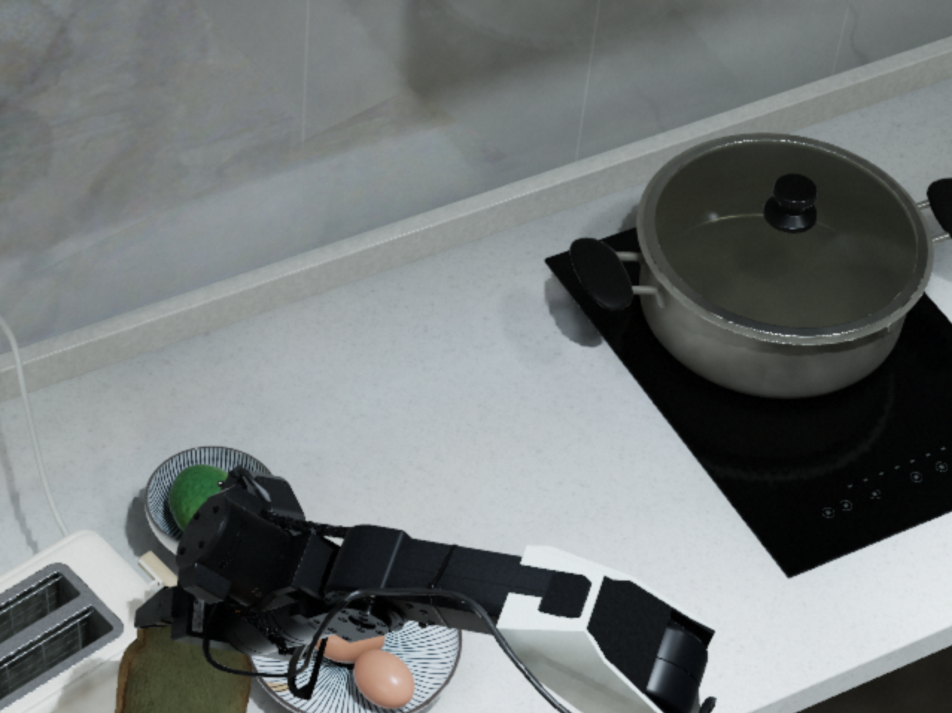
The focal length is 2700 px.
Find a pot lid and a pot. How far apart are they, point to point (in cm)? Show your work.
Pot lid: pixel (788, 241), depth ≈ 244.0 cm
Pot: pixel (727, 359), depth ≈ 244.1 cm
Offset across the image ≈ 12.0 cm
Depth offset = 244.1 − 244.0 = 0.1 cm
Total distance = √(offset across the image² + depth offset²) = √(12.0² + 0.1²) = 12.0 cm
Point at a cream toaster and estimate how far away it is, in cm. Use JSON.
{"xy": [43, 646], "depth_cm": 208.9}
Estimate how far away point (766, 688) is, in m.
2.269
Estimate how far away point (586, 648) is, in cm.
168.1
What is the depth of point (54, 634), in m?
2.076
